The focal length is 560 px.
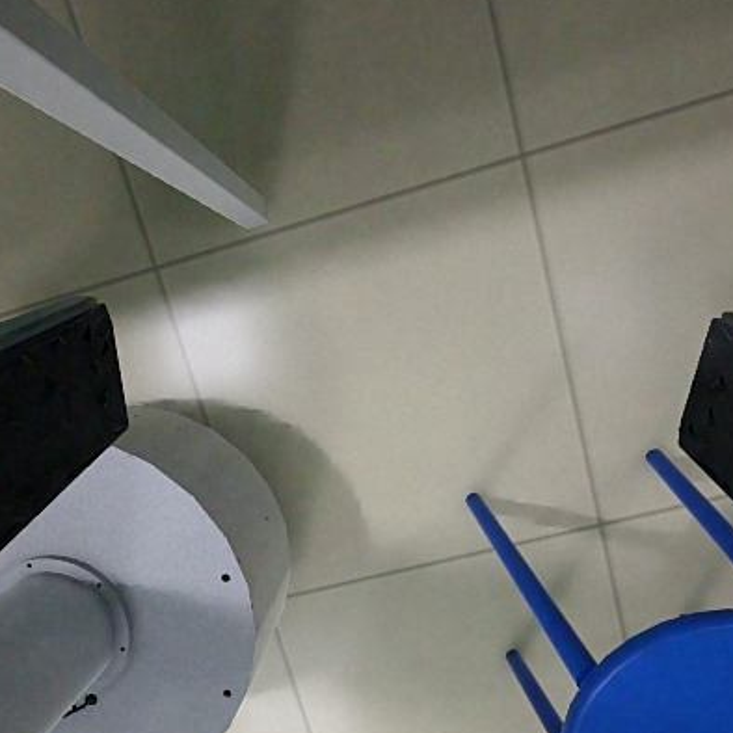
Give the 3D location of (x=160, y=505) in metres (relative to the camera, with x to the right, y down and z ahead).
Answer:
(-0.249, 0.172, 0.667)

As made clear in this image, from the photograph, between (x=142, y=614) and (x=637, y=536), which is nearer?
(x=142, y=614)

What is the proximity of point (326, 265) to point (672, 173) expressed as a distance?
1.753 ft

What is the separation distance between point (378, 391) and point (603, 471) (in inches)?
15.51

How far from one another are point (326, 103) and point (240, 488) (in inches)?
23.16

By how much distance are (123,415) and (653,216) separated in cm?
94.0

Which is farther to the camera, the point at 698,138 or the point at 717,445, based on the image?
the point at 698,138

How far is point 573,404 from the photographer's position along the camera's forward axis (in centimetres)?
90.2

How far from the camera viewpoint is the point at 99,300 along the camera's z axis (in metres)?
0.95

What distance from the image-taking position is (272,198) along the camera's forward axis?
36.00 inches

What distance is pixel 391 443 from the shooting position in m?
0.93

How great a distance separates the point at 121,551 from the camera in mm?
675

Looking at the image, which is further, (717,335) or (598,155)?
(598,155)

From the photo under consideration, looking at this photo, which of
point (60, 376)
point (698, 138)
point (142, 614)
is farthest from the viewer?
point (698, 138)

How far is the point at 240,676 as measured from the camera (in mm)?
677

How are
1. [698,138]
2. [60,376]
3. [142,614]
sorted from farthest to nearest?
[698,138] > [142,614] > [60,376]

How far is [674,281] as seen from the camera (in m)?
0.88

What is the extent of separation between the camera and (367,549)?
945 millimetres

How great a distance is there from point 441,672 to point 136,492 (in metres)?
0.64

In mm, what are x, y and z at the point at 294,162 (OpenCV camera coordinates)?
(-109, -304, 908)

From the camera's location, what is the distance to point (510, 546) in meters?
0.73

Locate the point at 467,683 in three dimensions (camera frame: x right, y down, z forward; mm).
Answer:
(184, 577, 949)

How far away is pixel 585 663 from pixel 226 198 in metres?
0.66
